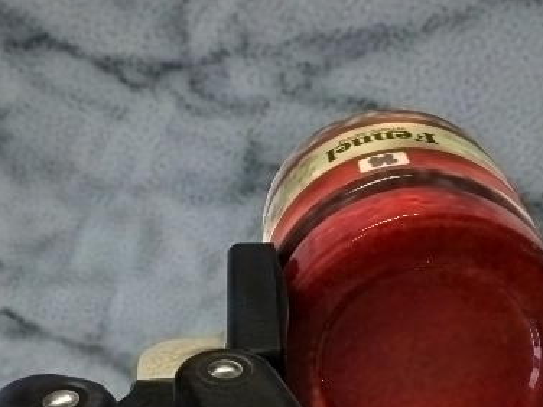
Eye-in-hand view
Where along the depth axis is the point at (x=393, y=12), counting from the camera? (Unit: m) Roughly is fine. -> 0.26 m.
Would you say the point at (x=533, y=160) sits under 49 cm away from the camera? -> Yes.
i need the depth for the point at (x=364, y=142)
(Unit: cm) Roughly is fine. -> 18 cm.
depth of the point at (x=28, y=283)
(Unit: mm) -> 280 mm.
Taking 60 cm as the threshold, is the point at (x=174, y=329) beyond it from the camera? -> No.
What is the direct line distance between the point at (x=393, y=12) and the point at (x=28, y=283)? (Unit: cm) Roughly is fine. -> 11 cm.
